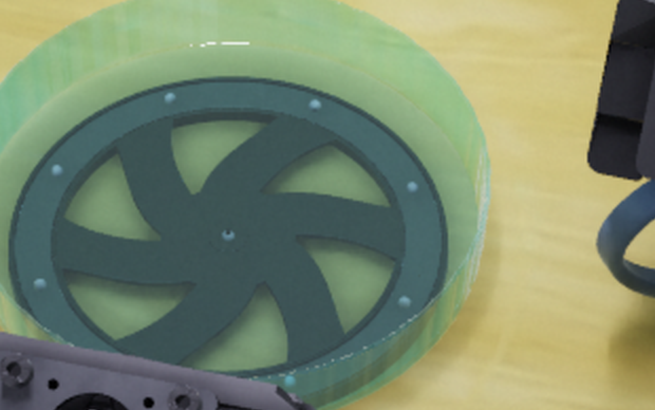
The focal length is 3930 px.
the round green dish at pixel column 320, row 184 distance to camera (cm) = 157
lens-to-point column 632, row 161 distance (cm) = 143
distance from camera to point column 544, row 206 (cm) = 158
